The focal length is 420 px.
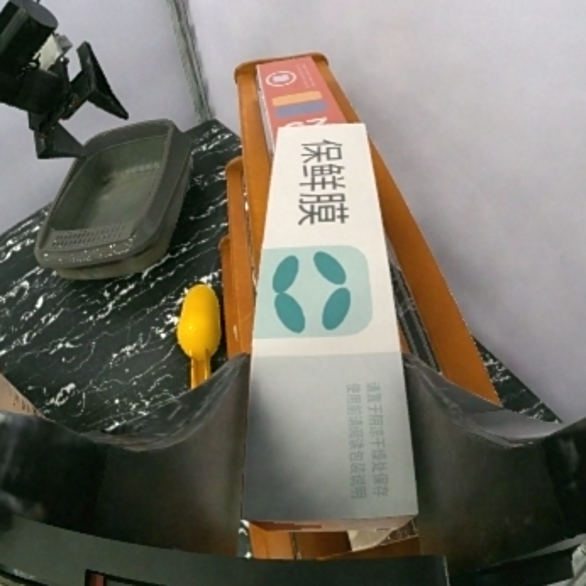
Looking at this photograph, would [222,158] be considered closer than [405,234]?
No

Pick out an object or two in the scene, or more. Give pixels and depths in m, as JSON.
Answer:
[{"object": "yellow scoop", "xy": [204, 304], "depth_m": 0.574}, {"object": "grey litter box", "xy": [122, 199], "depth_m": 0.820}]

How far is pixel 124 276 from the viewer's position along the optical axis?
67.9 centimetres

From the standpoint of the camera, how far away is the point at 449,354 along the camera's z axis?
0.193 metres

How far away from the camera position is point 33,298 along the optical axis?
68.3 cm

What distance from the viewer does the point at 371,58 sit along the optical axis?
0.437 meters

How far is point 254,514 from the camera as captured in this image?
0.101 m

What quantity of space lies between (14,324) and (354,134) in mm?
716

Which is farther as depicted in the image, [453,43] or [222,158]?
[222,158]

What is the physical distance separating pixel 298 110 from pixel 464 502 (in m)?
0.286

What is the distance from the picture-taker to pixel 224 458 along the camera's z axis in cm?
10.1

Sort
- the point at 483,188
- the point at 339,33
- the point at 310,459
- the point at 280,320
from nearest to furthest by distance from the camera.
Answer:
the point at 310,459 → the point at 280,320 → the point at 483,188 → the point at 339,33

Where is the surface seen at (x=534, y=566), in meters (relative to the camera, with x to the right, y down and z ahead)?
(0.045, 0.053, 0.059)

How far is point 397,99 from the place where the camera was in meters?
0.443

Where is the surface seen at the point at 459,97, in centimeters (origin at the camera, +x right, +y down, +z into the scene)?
(16.3, -19.7, 36.3)

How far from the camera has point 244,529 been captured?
0.413m

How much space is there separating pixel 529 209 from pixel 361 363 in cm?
33.6

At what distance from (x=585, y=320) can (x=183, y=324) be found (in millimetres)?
483
